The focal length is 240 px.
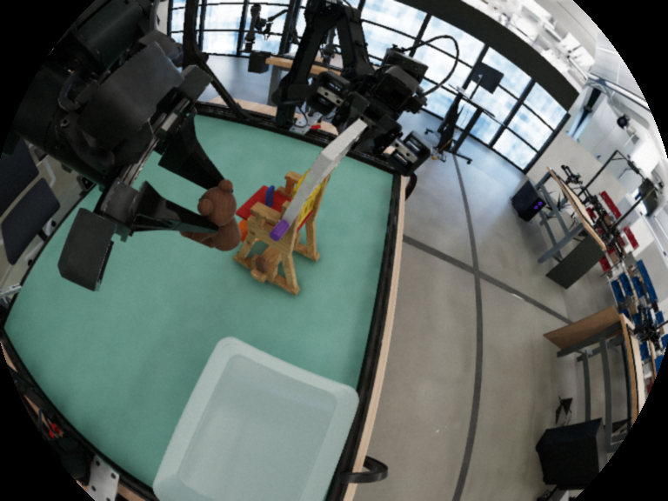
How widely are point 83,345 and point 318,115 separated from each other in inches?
35.03

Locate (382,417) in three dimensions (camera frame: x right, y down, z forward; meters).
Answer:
(0.249, 0.865, 1.006)

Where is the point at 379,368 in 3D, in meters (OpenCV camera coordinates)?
(0.074, 0.191, 0.349)

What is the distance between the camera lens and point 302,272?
412 mm

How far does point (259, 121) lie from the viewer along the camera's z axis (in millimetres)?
623

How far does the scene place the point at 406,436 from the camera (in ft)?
3.16

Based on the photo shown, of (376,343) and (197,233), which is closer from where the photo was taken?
(197,233)

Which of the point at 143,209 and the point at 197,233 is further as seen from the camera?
the point at 197,233

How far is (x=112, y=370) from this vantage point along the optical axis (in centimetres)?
21.9

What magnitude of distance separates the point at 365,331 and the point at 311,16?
64.6 centimetres

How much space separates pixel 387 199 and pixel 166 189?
1.760ft

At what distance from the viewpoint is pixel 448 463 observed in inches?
34.65

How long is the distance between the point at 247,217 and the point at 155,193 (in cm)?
18.3

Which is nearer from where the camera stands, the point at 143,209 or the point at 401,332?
the point at 143,209

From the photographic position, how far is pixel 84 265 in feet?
0.24

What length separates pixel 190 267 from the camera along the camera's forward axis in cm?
35.8

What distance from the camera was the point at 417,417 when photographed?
1037 mm
